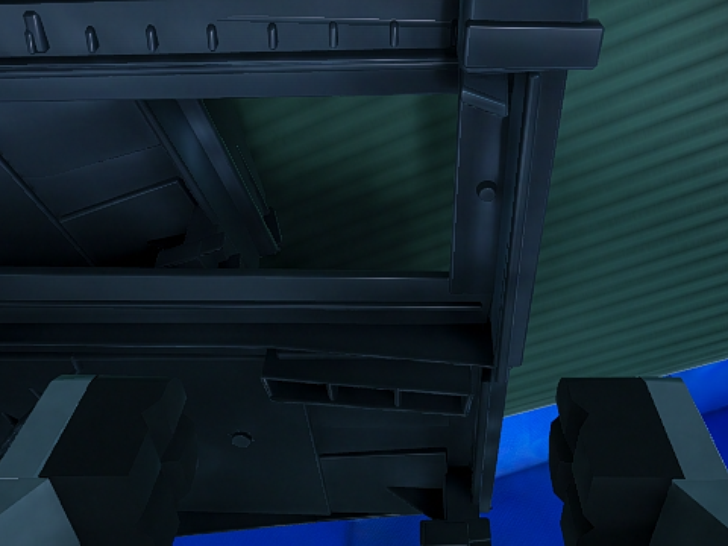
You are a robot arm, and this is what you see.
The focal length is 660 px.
Measure the gap from the fingertips to the spot at <114, 285>. (in cm) A rough figure will do. Tell me briefly.
Answer: The gap is 8 cm.
Okay so which is closer to the fingers, the spot at <188, 156> or the spot at <185, 41>? Tell me briefly.
Answer: The spot at <185, 41> is the closer one.
